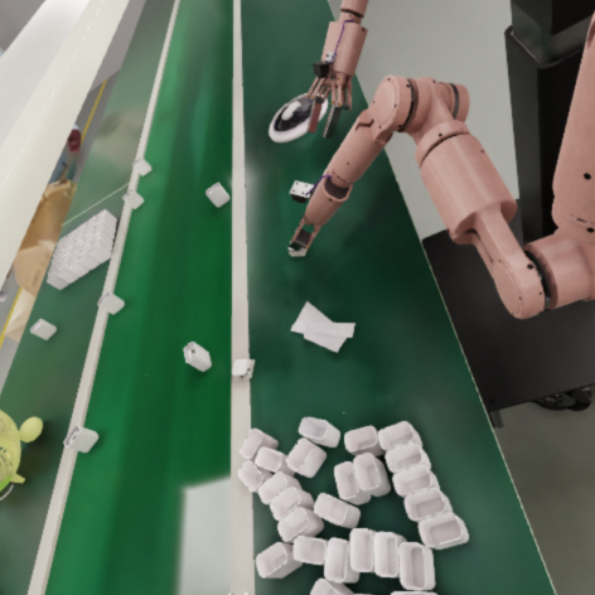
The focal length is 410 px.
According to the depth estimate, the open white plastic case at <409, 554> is 44 centimeters from the camera.
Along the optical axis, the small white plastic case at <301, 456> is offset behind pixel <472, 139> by 13 centimeters.
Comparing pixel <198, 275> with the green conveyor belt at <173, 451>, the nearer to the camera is the green conveyor belt at <173, 451>.
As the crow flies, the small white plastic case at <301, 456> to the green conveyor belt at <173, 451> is 28 centimeters.
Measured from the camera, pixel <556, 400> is 103 centimeters away.
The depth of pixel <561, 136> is 63 centimeters.
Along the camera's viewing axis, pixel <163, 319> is 95 centimeters out.
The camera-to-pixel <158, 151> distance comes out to 153 centimeters.
